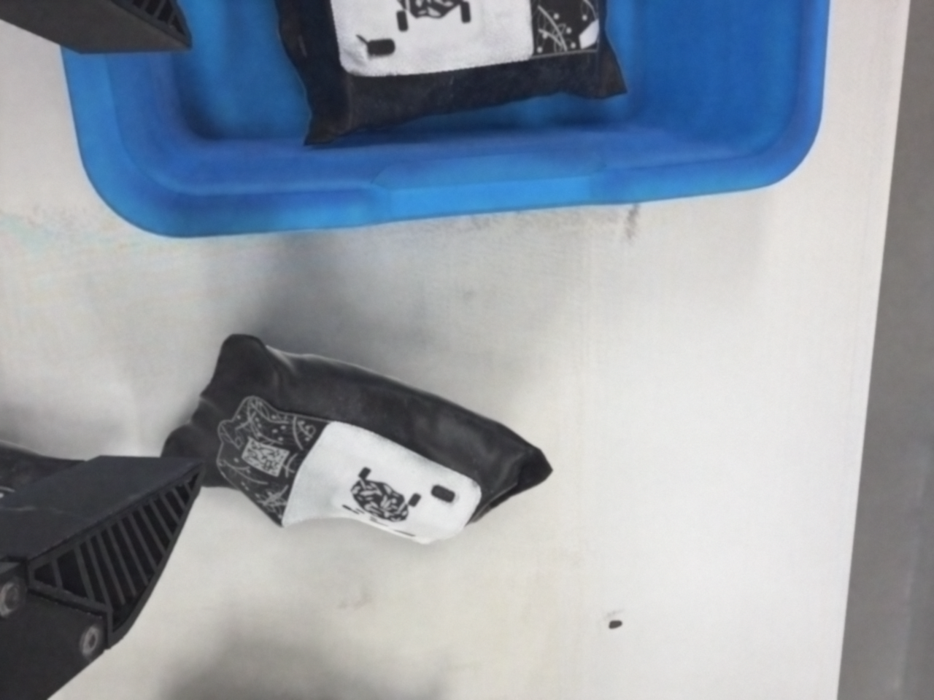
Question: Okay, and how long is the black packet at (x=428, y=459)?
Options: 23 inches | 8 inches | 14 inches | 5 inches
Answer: 5 inches

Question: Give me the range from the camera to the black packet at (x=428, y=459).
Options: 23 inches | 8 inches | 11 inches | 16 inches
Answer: 11 inches

